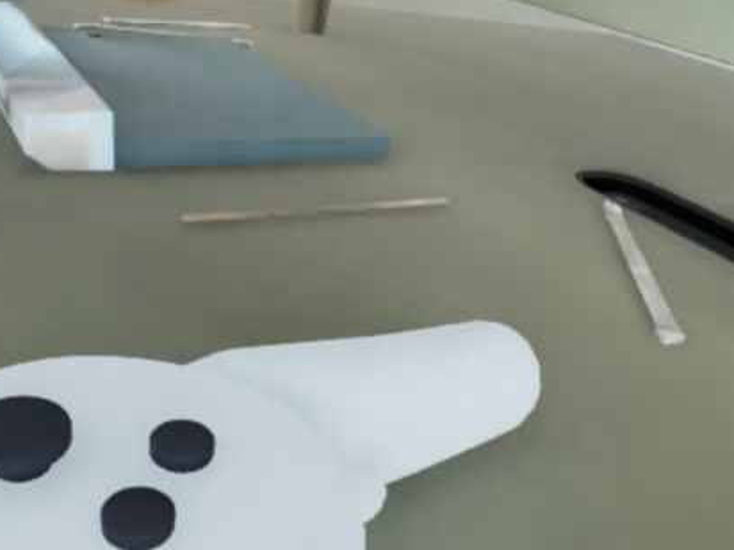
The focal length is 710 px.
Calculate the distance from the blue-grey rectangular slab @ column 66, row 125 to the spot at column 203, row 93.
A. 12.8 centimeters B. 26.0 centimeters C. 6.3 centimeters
A. 12.8 centimeters
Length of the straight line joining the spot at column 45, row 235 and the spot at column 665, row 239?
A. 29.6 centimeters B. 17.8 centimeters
A. 29.6 centimeters
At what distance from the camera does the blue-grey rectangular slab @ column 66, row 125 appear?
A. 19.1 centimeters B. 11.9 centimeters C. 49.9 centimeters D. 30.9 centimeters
D. 30.9 centimeters
